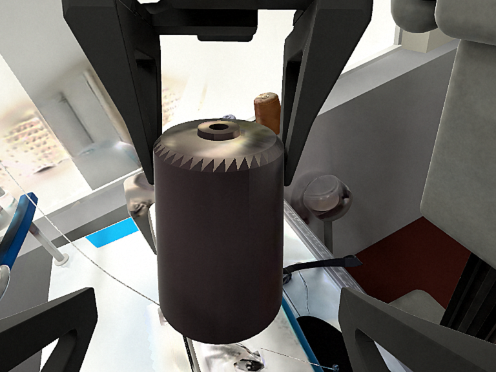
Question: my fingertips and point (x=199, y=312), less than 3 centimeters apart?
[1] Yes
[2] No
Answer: [2] No

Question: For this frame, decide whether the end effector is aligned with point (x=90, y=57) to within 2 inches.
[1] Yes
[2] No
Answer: [2] No

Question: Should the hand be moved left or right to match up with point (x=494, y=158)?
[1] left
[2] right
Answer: [2] right

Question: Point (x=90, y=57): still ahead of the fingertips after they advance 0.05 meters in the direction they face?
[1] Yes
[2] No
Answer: [2] No

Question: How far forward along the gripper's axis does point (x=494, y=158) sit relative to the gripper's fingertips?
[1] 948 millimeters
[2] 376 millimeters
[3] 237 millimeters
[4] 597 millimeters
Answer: [3] 237 millimeters

